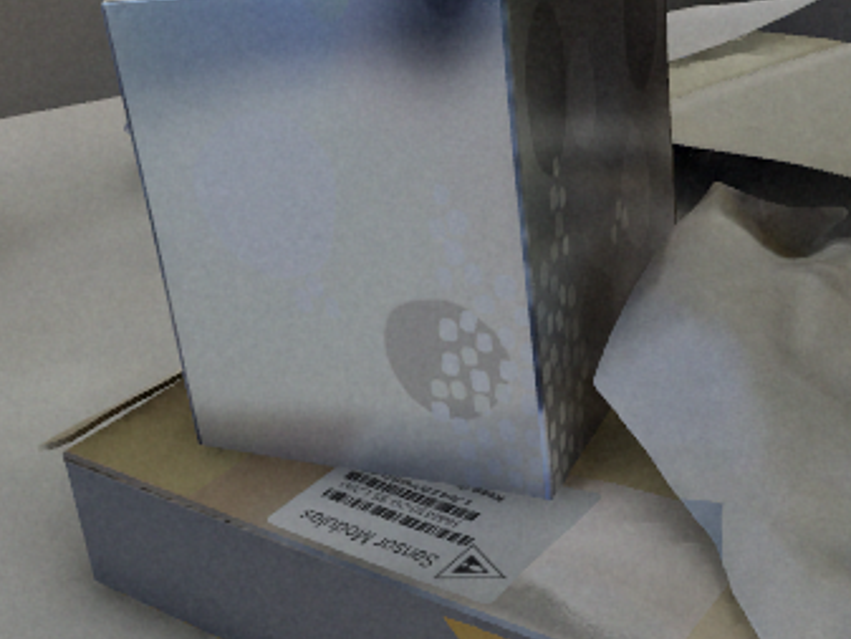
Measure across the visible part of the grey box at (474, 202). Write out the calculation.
Physical size ≈ 15.1 cm
Opposite edges: (149, 216), (673, 195)
Size in pixels = √((673 − 149)² + (216 − 195)²) = 524 px
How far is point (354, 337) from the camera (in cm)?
31.5
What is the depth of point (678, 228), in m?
0.347
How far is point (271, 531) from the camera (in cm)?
31.5
